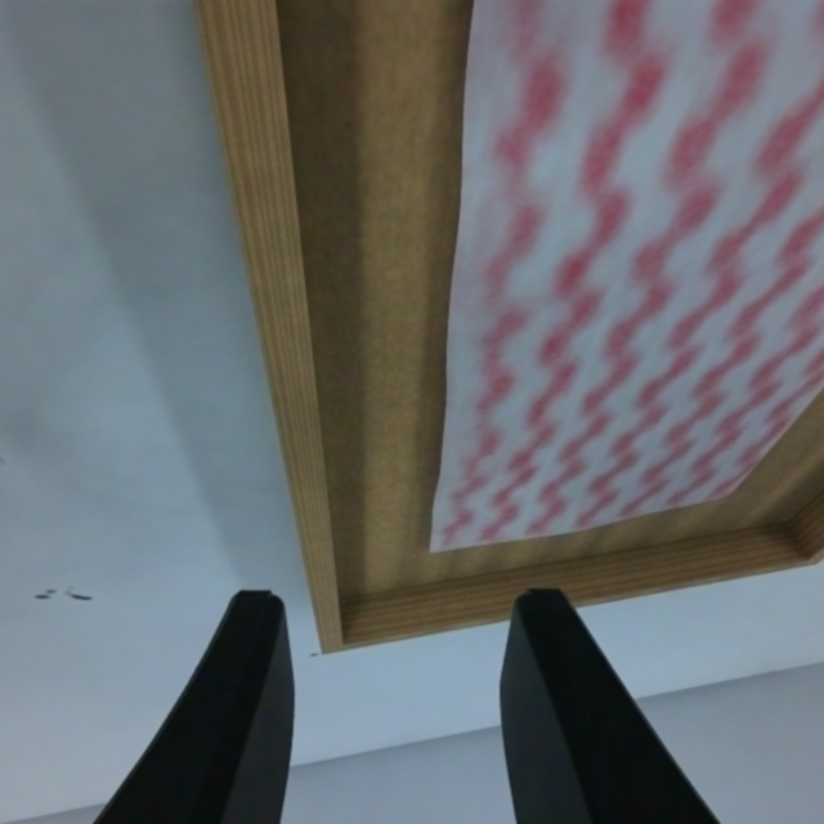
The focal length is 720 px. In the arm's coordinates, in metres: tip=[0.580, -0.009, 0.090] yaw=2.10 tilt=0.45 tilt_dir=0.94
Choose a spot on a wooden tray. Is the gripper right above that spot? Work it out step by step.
Wooden tray: pixel (252, 122)
Spot straight below the gripper: (330, 301)
Gap right in the picture ≈ -0.007 m
Gap up in the picture ≈ 0.051 m
Picture right, in the arm's axes = (cos(yaw), sin(yaw)) = (cos(2.10), sin(2.10)) = (-0.505, 0.863)
Picture up, in the arm's axes = (-sin(yaw), cos(yaw)) = (-0.863, -0.505)
Move = gap right * picture right + gap up * picture up = -0.007 * (-0.505, 0.863) + 0.051 * (-0.863, -0.505) = (-0.040, -0.032) m
Goal = tip + move = (0.580, -0.009) + (-0.040, -0.032) = (0.540, -0.041) m
Distance to move = sqrt((-0.040)^2 + (-0.032)^2) = 0.051 m
Lined up (within 0.02 m)? 0.051 >= 0.02, so no
